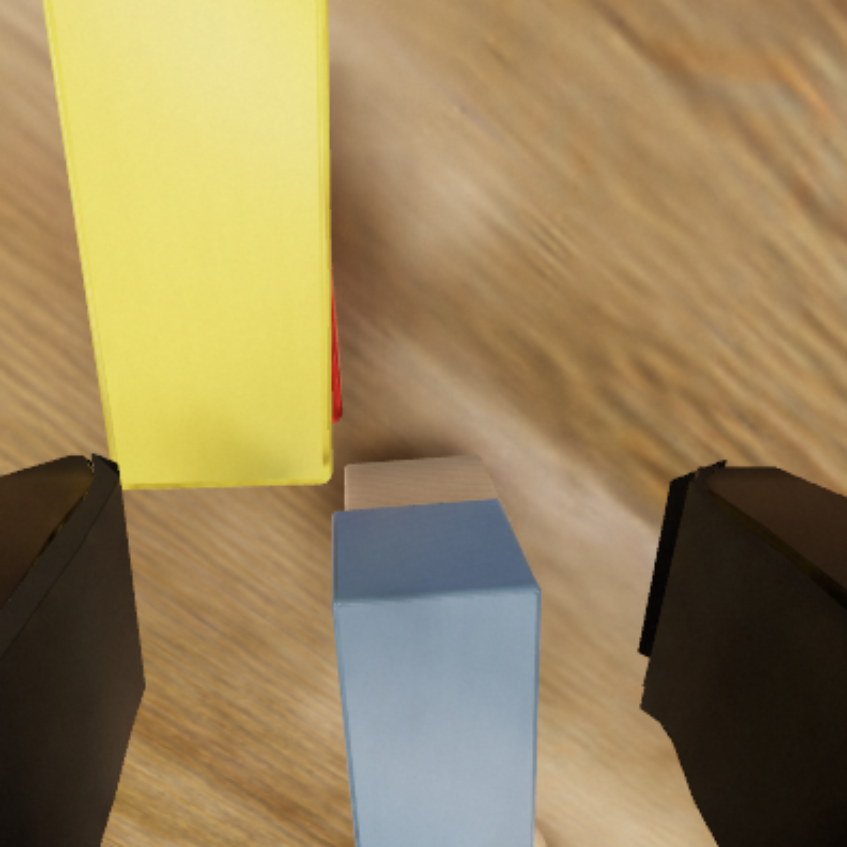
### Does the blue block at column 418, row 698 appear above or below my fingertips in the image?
Below

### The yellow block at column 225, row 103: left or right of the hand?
Left

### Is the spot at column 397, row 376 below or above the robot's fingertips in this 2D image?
Above

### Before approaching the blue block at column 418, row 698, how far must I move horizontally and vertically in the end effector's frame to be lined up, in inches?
0.3 in to the right, 1.5 in down

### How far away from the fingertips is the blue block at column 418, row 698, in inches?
1.9 in

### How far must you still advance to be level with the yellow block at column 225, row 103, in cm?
2.6 cm

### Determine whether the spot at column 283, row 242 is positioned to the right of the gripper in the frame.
No

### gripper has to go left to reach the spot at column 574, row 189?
No

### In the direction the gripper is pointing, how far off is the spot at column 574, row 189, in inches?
3.4 in

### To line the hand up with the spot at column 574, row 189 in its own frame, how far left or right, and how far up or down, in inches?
1.5 in to the right, 1.1 in up

